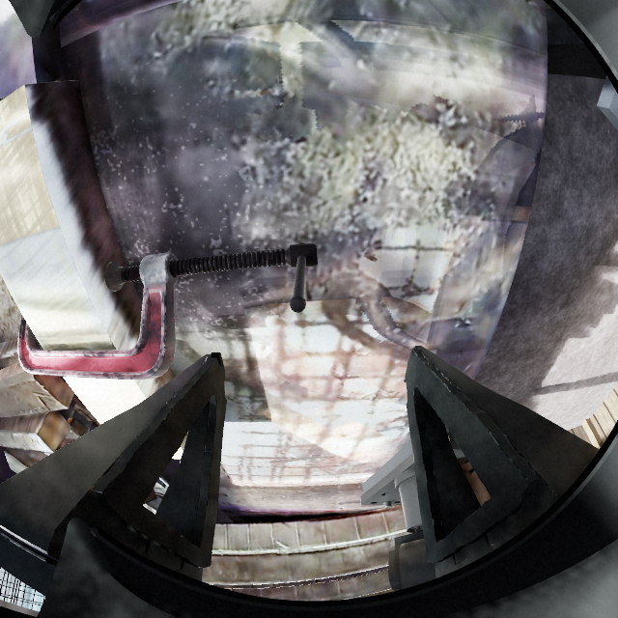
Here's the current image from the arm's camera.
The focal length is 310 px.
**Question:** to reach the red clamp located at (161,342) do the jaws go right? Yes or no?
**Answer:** no

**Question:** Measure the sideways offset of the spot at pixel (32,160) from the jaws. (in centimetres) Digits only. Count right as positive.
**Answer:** -12.7

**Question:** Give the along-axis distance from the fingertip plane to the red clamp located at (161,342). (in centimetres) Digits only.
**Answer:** 3.8

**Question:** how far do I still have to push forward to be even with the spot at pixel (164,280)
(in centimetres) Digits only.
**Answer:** 6.2

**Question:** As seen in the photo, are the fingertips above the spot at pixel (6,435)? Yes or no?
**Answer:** yes

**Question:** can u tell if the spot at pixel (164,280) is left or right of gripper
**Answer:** left

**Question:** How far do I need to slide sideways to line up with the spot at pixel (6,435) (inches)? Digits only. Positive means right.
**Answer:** -12.9

